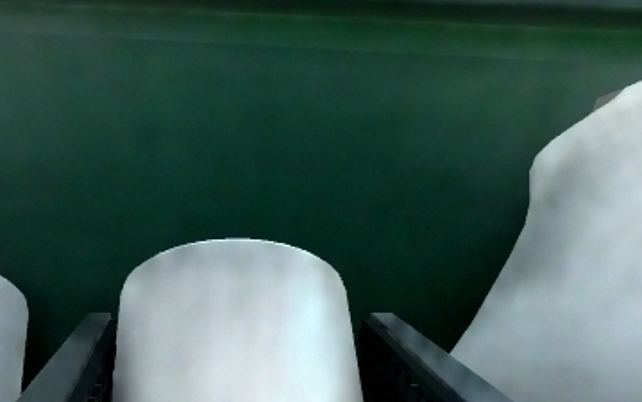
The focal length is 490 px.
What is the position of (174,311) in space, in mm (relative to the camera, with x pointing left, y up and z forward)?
(24, -18, 73)

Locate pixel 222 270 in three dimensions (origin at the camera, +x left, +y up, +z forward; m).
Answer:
(0.017, -0.011, 0.077)

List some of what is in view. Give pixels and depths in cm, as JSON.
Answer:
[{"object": "green conveyor belt", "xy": [108, 24], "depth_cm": 22.5}]

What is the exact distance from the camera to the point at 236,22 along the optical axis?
242 millimetres

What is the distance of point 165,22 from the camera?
23.3 cm

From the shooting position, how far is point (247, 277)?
0.253ft

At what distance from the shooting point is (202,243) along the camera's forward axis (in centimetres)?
8.0

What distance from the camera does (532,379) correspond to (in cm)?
10.3

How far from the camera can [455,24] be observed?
0.274 metres

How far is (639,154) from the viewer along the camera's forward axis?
13.5 cm

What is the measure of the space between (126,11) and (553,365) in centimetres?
22.9

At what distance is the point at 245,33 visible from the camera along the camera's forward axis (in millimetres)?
238
